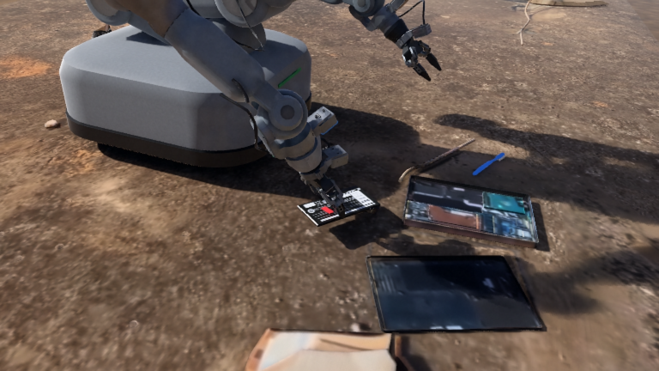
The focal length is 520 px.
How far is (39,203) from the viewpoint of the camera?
1.218 m

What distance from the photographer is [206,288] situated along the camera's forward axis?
1020 millimetres

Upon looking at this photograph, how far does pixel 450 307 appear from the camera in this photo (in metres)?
1.017

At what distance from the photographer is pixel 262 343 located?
90.7cm

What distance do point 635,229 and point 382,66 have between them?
122.6cm

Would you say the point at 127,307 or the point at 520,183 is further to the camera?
the point at 520,183

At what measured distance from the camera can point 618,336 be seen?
984 millimetres

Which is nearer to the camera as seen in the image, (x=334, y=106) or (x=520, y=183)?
(x=520, y=183)

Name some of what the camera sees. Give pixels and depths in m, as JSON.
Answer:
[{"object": "cardboard sheet", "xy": [275, 343], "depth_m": 0.909}, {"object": "dark laptop cover", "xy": [460, 301], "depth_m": 1.033}, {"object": "black battery pack", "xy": [363, 203], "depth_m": 1.220}]

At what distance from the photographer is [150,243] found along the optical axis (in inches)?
44.24

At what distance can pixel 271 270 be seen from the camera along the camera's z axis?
3.527 feet

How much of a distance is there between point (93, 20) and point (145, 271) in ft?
6.262

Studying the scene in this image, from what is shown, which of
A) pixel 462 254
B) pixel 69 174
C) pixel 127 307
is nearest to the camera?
pixel 127 307

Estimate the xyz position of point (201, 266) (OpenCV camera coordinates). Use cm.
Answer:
(-26.4, 16.7, 107.2)

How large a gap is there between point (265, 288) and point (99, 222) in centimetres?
43.5

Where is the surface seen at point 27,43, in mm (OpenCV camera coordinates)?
(-1251, -589, 2161)

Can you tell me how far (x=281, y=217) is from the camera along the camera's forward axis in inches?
48.65

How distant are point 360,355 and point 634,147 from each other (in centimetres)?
130.4
